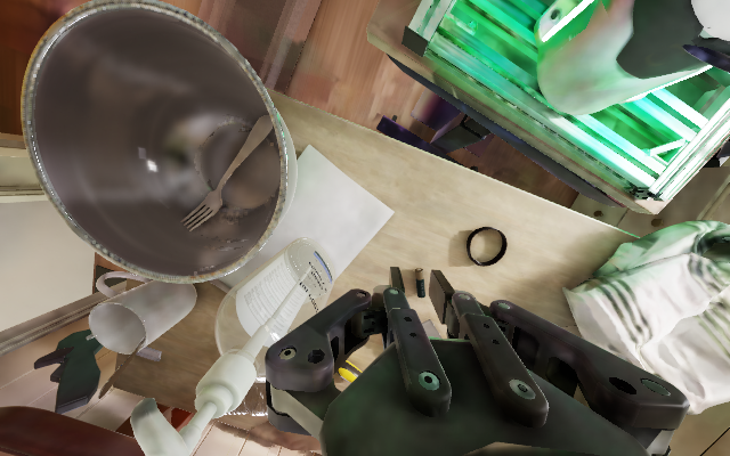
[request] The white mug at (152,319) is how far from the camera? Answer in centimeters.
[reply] 29.4 cm
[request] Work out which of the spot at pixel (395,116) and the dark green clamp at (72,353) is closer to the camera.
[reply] the dark green clamp at (72,353)
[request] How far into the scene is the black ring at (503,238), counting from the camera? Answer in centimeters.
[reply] 33.6 cm
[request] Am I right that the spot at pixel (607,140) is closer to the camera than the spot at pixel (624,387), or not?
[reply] no
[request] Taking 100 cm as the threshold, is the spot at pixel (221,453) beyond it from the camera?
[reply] no
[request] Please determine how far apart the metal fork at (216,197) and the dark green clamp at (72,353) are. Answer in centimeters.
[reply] 38.5 cm
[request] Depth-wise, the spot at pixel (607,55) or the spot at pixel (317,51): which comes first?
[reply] the spot at pixel (607,55)
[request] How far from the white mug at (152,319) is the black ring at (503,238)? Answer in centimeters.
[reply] 52.9 cm
